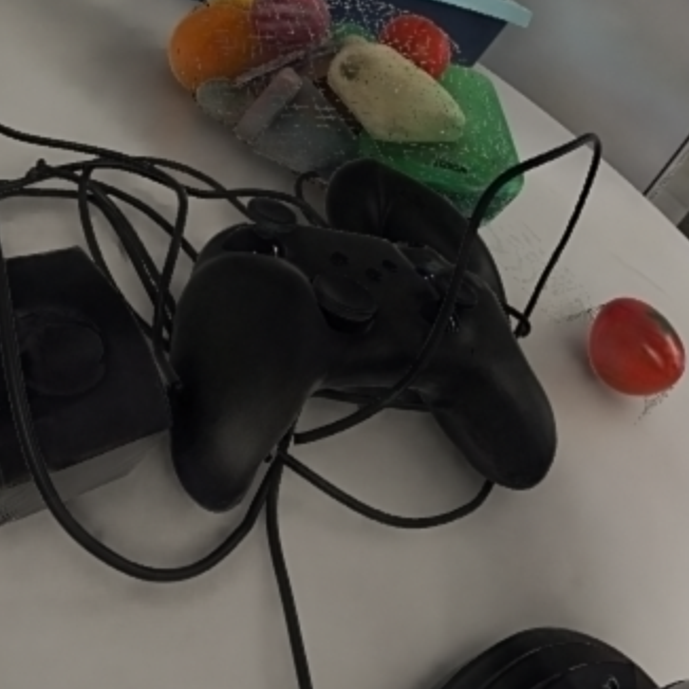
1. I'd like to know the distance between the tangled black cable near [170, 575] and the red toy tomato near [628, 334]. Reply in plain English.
Straight-line distance, the tangled black cable near [170, 575] to the red toy tomato near [628, 334]: 0.278 m.
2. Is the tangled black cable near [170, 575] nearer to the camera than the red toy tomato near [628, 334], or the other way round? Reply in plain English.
Of the red toy tomato near [628, 334] and the tangled black cable near [170, 575], nearest the camera position is the tangled black cable.
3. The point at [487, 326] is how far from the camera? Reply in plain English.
The point at [487, 326] sits 0.236 m from the camera.
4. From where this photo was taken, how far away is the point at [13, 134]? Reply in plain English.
The point at [13, 134] lies at roughly 0.231 m from the camera.
